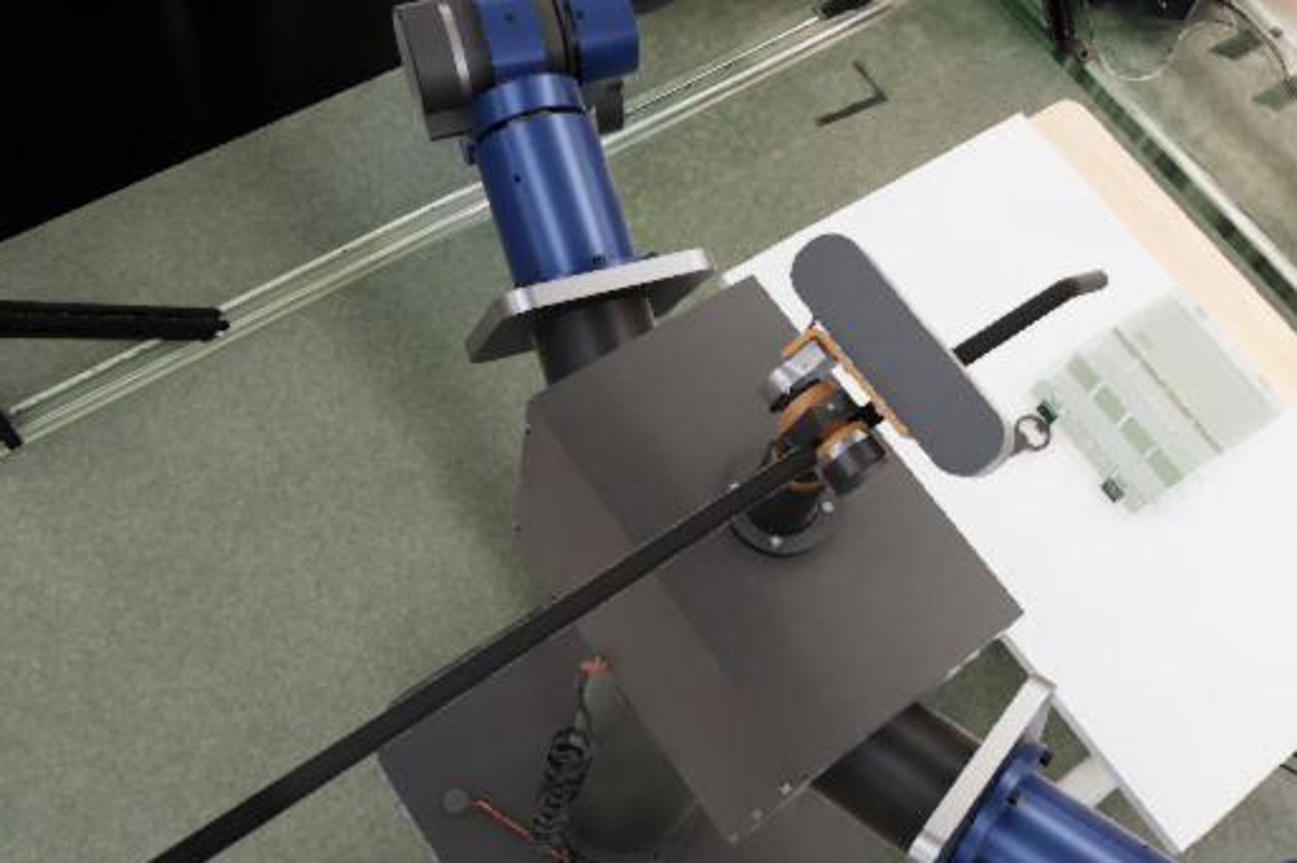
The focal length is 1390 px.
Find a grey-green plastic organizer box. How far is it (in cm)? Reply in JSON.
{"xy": [1119, 415], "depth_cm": 161.8}
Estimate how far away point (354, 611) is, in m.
2.082
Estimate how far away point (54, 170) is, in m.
2.162
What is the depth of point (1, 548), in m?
2.037
